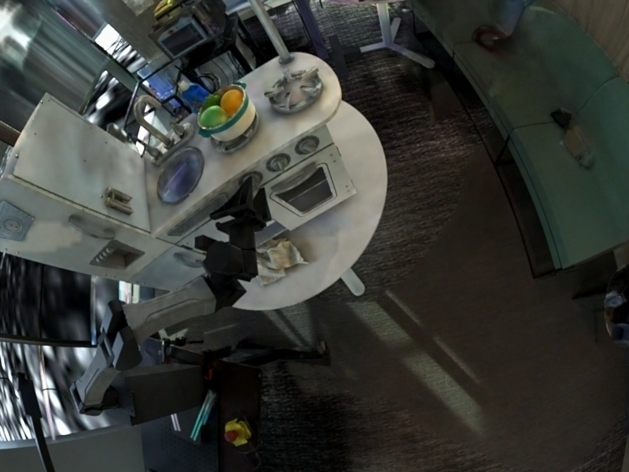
closer to camera: the spot at pixel (554, 118) or the sink basin at (173, 185)?
sink basin at (173, 185)

closer to camera: the spot at pixel (582, 212) or the spot at pixel (126, 228)?
spot at pixel (126, 228)

closer to camera: the spot at pixel (589, 157) or the spot at pixel (276, 154)?
spot at pixel (276, 154)

closer to camera: the spot at pixel (172, 145) or the spot at pixel (243, 133)?
spot at pixel (243, 133)

In the actual world, the spot at pixel (276, 154) is how far from the sink basin at (173, 185)? [centimeters] Number only.
32.4

Measure the straight-line distance from the spot at pixel (589, 157) to the spot at pixel (126, 228). [centimeters] Number only.
200.7

